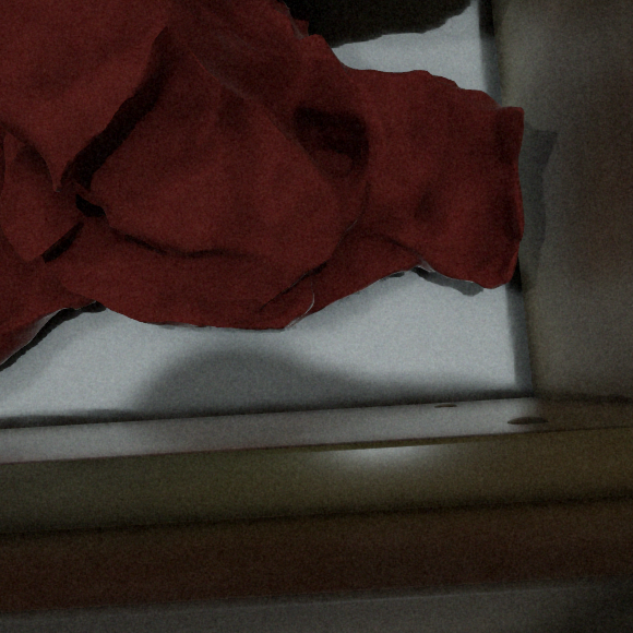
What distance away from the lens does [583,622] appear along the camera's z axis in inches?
2.42

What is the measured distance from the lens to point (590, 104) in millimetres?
170

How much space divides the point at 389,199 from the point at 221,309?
7.3 centimetres

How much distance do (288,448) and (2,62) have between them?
0.397ft

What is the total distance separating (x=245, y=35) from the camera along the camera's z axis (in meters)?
0.20

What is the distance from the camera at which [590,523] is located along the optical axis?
8.4cm

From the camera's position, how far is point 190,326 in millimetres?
218

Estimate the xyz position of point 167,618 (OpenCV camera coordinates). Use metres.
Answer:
(-0.016, 0.033, 0.062)

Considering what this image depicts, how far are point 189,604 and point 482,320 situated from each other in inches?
7.78

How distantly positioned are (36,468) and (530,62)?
0.21 meters

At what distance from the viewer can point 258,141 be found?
0.17 m

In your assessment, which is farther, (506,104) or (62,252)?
(506,104)

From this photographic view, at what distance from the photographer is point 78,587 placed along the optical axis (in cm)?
7.0

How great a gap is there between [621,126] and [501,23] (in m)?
0.12

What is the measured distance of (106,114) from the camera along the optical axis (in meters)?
0.15

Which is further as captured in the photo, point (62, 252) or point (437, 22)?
point (437, 22)

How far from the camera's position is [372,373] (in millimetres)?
238

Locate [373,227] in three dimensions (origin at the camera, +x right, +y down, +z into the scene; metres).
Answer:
(0.022, -0.033, 0.213)

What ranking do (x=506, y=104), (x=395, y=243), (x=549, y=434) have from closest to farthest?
(x=549, y=434)
(x=395, y=243)
(x=506, y=104)

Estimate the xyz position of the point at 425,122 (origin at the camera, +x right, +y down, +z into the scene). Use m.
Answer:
(0.040, -0.072, 0.209)

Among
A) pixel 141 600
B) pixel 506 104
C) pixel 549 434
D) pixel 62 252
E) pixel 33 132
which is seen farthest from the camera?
pixel 506 104

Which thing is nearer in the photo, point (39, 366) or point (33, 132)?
point (33, 132)

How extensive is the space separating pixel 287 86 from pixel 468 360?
0.426ft
